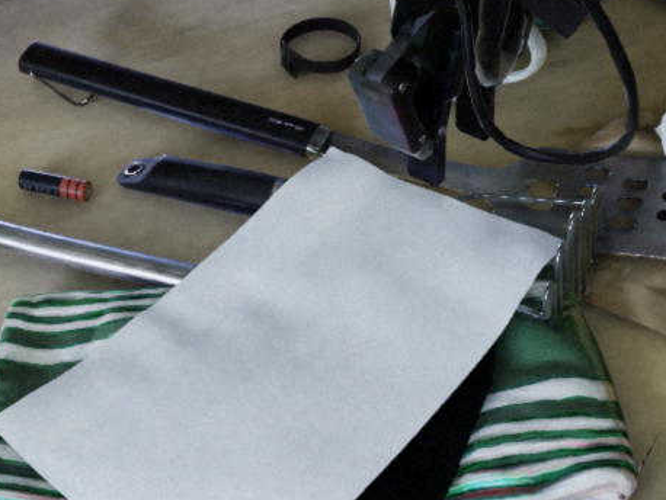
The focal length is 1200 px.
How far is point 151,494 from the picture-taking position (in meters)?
0.59

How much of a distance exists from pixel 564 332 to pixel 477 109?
194mm

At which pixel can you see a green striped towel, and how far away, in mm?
(540, 467), 603 mm

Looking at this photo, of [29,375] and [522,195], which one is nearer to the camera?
[29,375]

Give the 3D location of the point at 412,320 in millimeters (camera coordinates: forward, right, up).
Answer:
(652, 42, -38)

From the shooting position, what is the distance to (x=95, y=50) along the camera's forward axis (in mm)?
899

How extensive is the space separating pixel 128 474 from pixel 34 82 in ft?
1.27

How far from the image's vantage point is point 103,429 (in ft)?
2.02

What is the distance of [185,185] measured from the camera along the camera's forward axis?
757 millimetres

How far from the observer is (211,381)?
63.3 cm

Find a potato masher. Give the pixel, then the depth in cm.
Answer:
(247, 199), 74.0 cm

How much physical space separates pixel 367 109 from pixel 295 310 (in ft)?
0.44

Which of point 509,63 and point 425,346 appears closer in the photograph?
point 509,63

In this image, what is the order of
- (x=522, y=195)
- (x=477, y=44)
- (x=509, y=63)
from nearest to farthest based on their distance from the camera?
(x=477, y=44) < (x=509, y=63) < (x=522, y=195)

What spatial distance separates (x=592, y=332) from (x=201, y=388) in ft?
0.70

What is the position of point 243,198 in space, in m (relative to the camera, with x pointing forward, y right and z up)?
(0.741, -0.056, 0.032)

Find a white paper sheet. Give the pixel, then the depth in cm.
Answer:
(365, 337), 65.0 cm

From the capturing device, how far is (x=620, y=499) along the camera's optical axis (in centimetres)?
59.7

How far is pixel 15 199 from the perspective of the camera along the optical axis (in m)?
0.79

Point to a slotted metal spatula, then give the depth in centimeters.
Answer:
(169, 96), 81.0 centimeters

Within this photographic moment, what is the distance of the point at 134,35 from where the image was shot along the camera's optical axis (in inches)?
35.77
